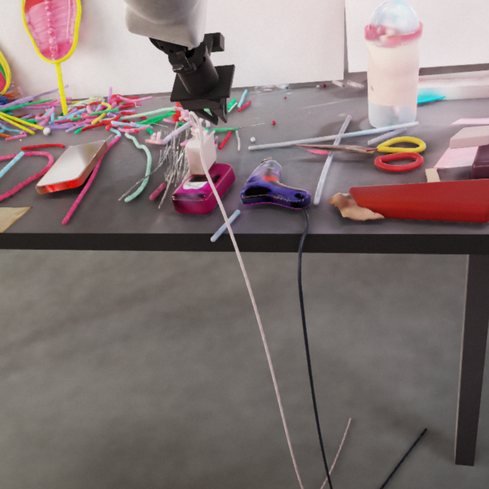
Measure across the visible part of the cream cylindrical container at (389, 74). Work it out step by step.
Physical size ~ 8.4 cm
Opposite edges: (367, 76), (418, 73)
Size in the image = sqrt((418 - 367)**2 + (76 - 73)**2) = 51 px
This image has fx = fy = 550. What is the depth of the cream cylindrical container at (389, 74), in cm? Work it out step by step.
Distance = focal length * physical size / size in the image = 550 * 8.4 / 51 = 90.6 cm
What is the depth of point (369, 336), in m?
1.556
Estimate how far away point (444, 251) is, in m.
0.710
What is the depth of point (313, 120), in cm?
103.6
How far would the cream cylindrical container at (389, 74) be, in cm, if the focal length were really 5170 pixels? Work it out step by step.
Distance = focal length * physical size / size in the image = 5170 * 8.4 / 51 = 851.5 cm
